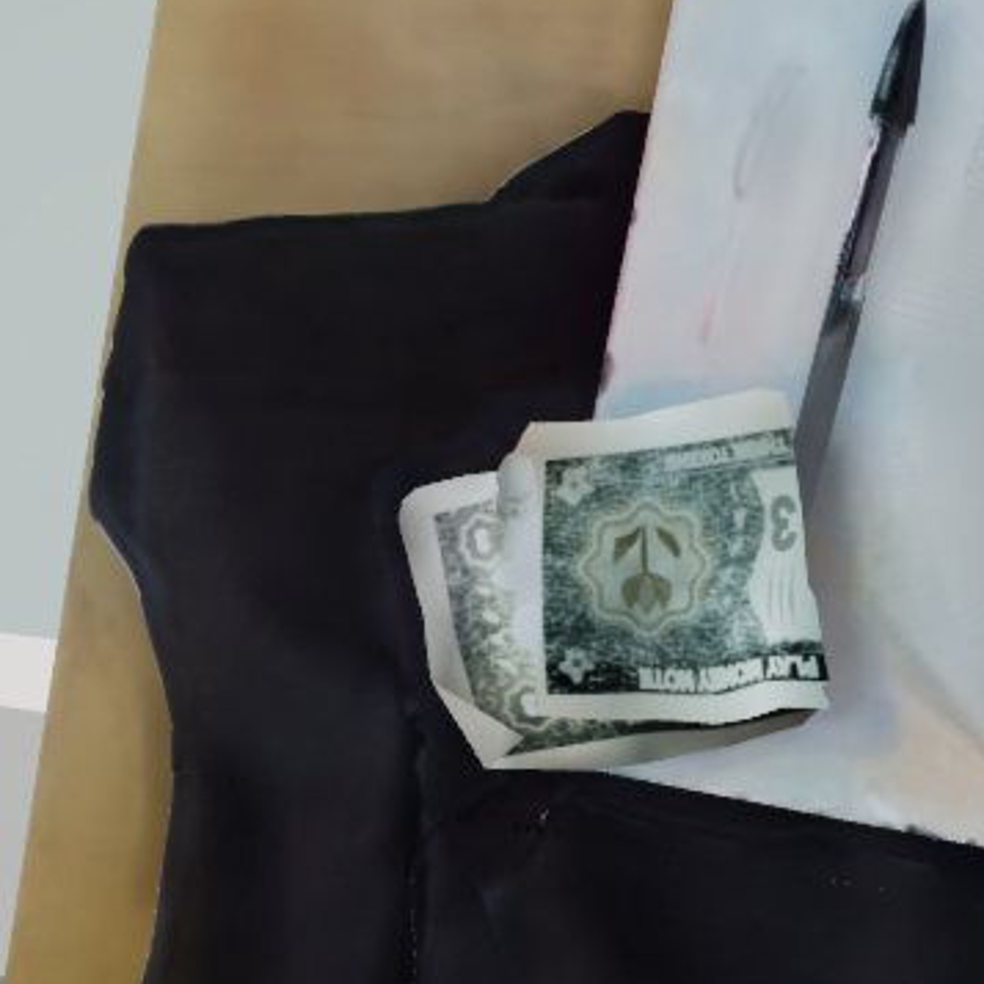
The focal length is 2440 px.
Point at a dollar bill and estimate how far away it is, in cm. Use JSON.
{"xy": [635, 616], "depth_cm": 51.6}
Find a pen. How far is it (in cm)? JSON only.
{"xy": [864, 221], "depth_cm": 52.0}
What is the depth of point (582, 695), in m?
0.515
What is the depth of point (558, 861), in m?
0.524
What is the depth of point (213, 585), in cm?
54.1
